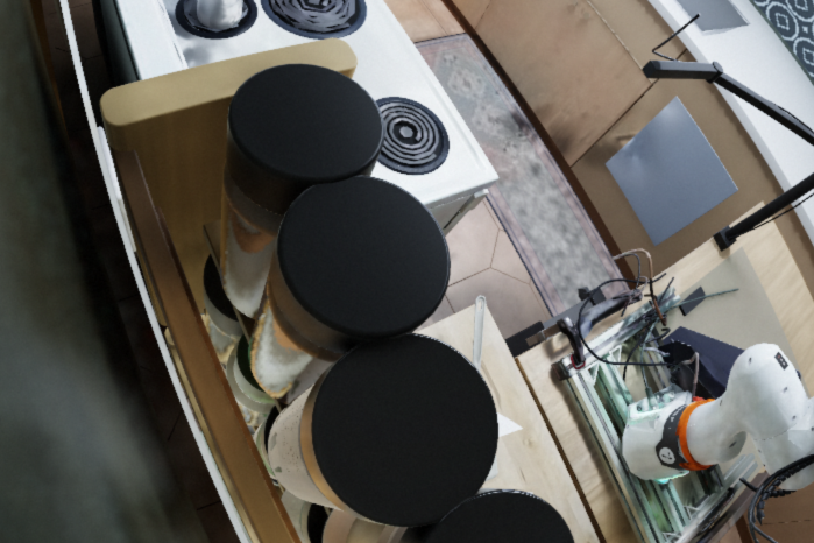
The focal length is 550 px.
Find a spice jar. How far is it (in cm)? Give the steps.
Pixel: (330, 238)
Opposite edges: (291, 204), (370, 341)
Span in the image = √((370 - 291)² + (341 - 204)²) = 158 px
Real span ≈ 3.9 cm
Depth = focal length · real span / span in the image = 550 · 3.9 / 158 = 13.6 cm
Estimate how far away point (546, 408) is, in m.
0.960
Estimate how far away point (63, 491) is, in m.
0.326
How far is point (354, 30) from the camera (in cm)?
117.9
